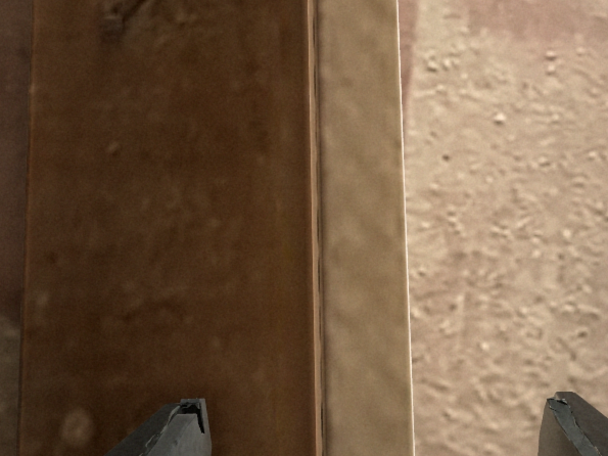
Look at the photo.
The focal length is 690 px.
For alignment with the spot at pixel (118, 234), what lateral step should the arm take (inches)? left: 2
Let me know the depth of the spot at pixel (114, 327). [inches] 5
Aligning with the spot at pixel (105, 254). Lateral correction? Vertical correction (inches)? left: 2 / up: 0
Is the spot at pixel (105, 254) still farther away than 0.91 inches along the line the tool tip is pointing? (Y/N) Y
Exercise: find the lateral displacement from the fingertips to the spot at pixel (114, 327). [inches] left: 2
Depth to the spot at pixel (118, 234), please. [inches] 5
